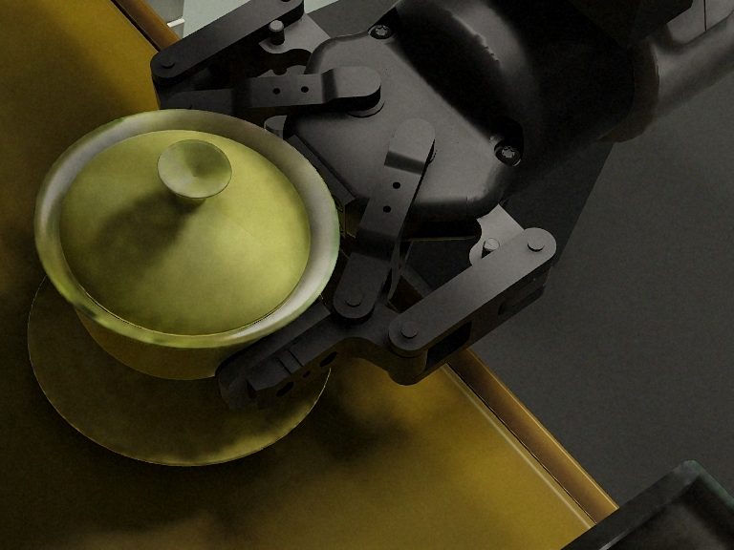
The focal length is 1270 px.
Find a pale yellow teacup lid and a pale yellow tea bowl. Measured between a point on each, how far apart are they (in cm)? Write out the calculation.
Pale yellow teacup lid: pixel (121, 222), depth ≈ 36.0 cm
Pale yellow tea bowl: pixel (164, 351), depth ≈ 36.0 cm
Difference in the image plane ≈ 3.9 cm
Depth difference = 36.0 - 36.0 = 0.0 cm
Total distance = √(difference in the image plane² + depth difference²) = √(3.9² + 0.0²) = 3.9 cm
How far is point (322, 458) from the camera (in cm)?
40.1
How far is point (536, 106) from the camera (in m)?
0.388
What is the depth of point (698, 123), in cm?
151.1
